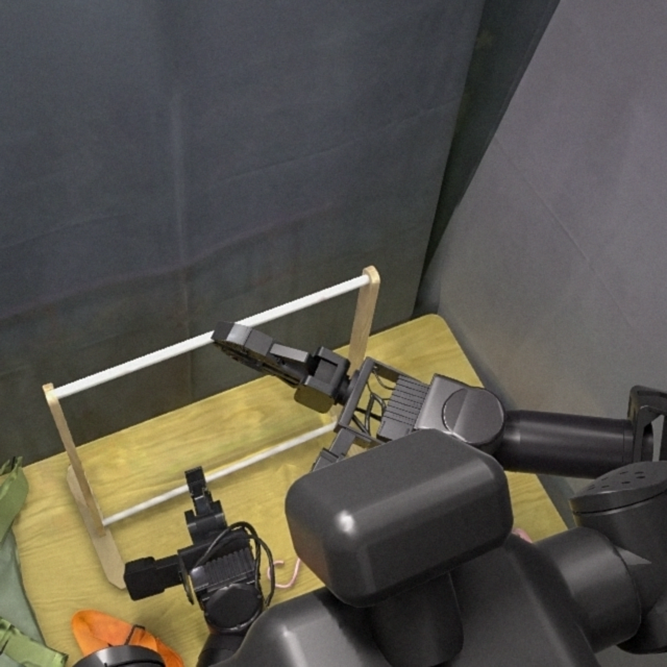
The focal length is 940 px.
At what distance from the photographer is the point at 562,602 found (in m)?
0.730

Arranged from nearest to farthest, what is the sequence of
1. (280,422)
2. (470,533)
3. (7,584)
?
(470,533) → (7,584) → (280,422)

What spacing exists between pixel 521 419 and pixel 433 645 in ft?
1.592

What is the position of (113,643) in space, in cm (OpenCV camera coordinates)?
(-33.1, 46.5, 140.4)

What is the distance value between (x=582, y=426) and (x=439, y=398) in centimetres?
17.2

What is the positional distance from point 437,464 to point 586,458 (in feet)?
1.577

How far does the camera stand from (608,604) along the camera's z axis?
747mm

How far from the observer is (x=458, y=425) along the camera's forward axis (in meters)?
1.085

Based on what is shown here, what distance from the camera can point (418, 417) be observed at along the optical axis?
3.617ft

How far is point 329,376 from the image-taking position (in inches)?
45.15

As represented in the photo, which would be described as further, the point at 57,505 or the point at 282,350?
the point at 57,505

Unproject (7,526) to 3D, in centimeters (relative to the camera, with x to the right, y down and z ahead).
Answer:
(-51.0, 30.3, 146.6)

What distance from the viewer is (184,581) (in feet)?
4.043

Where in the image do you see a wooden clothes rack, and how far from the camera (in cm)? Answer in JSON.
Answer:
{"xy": [98, 536], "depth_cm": 149.0}

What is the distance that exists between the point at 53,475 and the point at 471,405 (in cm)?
79.6

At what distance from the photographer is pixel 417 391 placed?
1.168 metres

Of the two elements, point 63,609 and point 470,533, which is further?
point 63,609

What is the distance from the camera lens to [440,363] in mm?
1742
